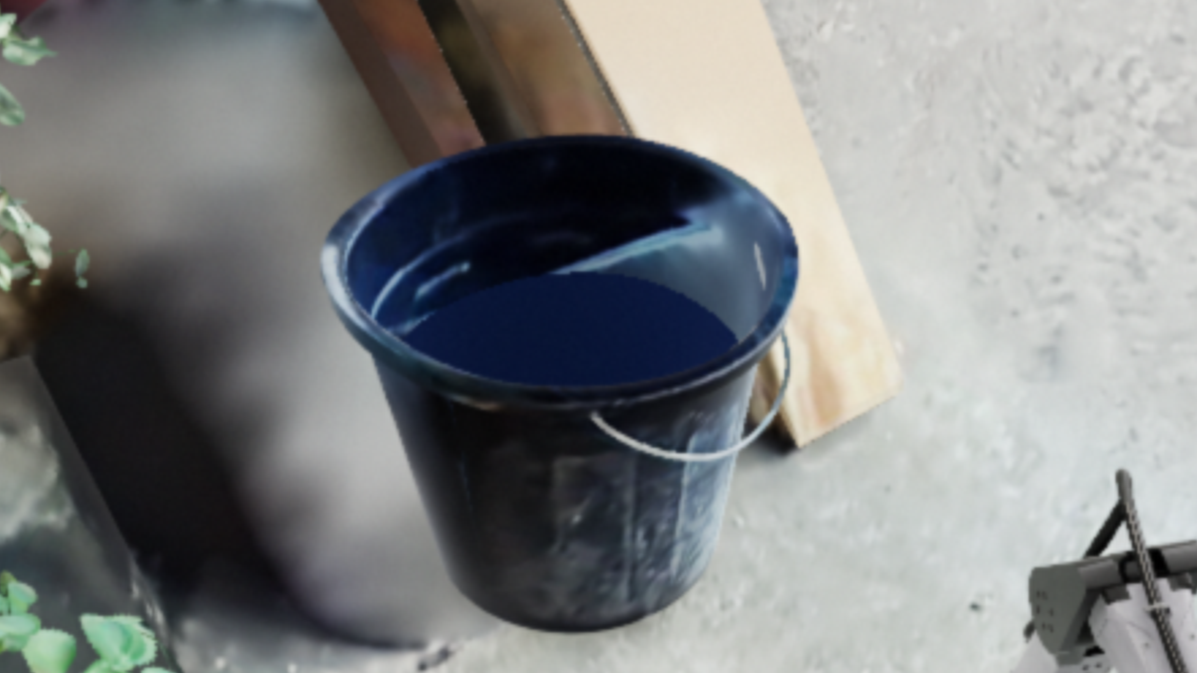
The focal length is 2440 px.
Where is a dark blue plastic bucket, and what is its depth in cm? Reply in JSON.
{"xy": [628, 359], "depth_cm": 237.6}
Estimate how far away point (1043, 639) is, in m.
1.744
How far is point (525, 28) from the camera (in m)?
2.992
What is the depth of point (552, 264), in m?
2.324
